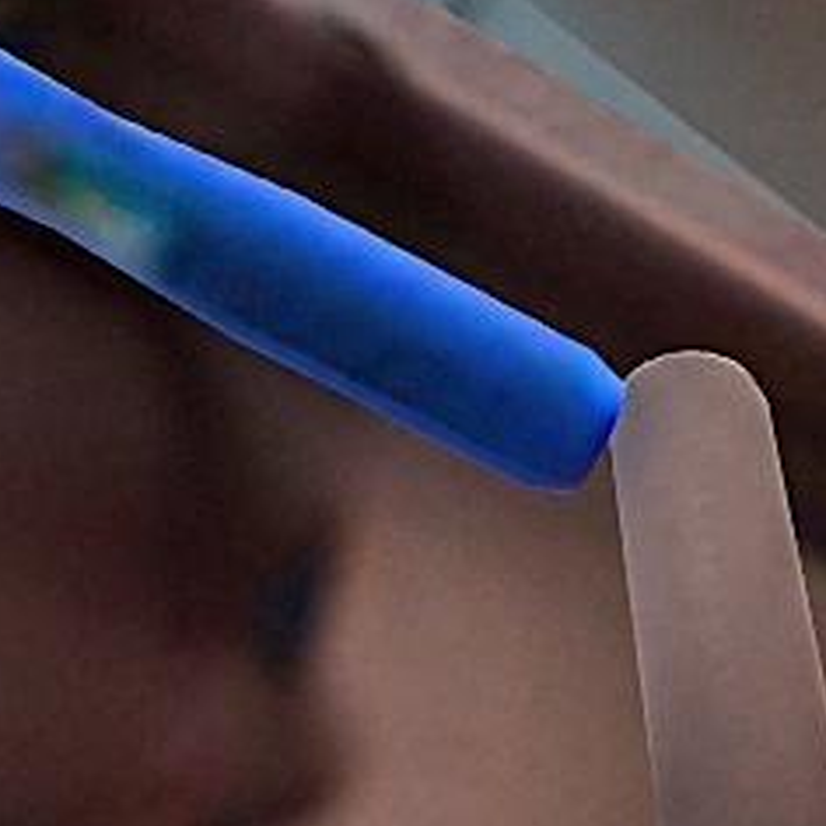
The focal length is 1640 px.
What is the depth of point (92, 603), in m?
0.277
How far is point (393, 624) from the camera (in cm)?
30.2
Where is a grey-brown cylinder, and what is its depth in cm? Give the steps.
Position in the image: (733, 631)
Edge pixels: (644, 705), (825, 682)
Apparent span = sqrt((825 - 644)^2 + (705 - 682)^2) = 182 px
Real span ≈ 3.3 cm
Depth = focal length * real span / apparent span = 1640 * 3.3 / 182 = 29.7 cm
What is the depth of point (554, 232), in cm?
37.0
